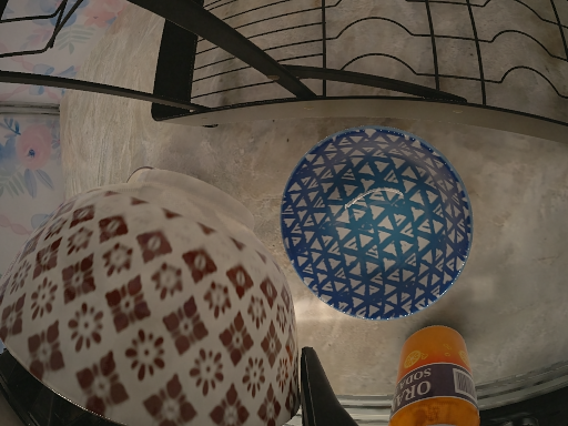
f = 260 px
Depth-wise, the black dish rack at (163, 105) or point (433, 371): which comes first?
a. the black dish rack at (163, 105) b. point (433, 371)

b.

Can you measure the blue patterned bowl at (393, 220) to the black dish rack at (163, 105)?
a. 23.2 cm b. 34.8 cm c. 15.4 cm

a.

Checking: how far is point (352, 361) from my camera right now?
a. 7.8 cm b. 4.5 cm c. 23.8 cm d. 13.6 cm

c.

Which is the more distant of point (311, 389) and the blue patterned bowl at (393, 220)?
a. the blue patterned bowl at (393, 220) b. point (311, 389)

a.

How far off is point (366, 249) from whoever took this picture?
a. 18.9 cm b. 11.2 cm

a.

